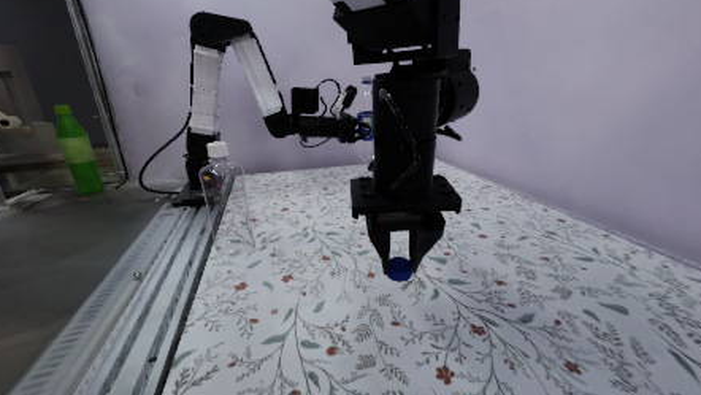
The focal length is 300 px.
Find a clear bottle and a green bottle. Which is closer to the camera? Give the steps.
Clear bottle: pixel (226, 211), depth ~ 47.8 cm
Green bottle: pixel (80, 168), depth ~ 79.6 cm
Compare the depths: 47.8 < 79.6
Answer: clear bottle
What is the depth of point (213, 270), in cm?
46.9
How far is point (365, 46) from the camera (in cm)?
25.4
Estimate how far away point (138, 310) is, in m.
0.387
